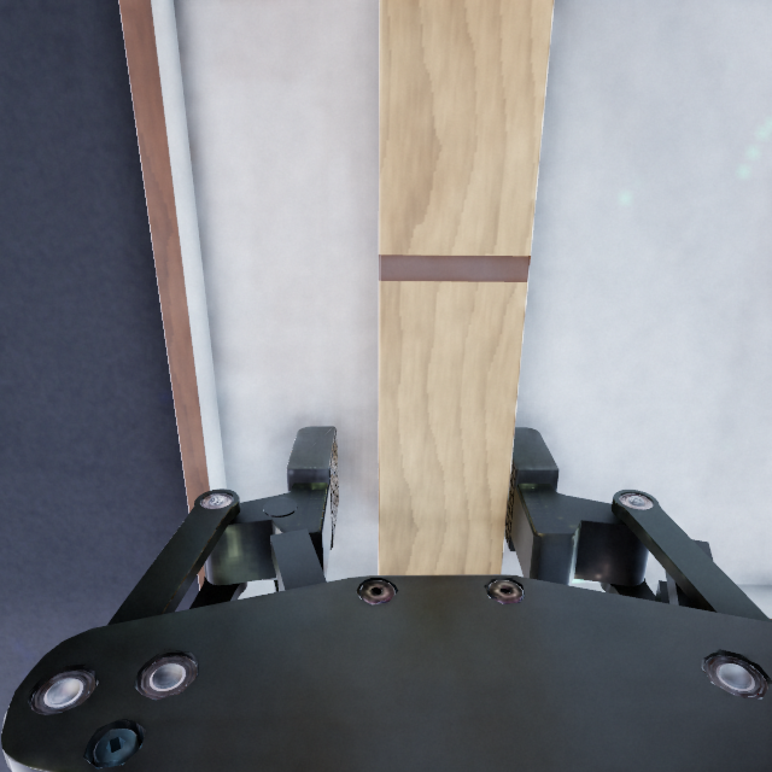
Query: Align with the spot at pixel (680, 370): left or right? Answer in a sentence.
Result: Relative to the gripper, the spot at pixel (680, 370) is on the right.
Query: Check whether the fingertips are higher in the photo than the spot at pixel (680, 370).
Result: No.
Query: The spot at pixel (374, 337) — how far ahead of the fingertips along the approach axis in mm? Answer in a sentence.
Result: Projected onto the approach axis, the distance from the fingertips to the spot at pixel (374, 337) comes to 10 mm.
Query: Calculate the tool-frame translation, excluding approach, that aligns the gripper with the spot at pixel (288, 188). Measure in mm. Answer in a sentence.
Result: The end effector points straight at the spot at pixel (288, 188) after shifting 25 mm left and 55 mm up.
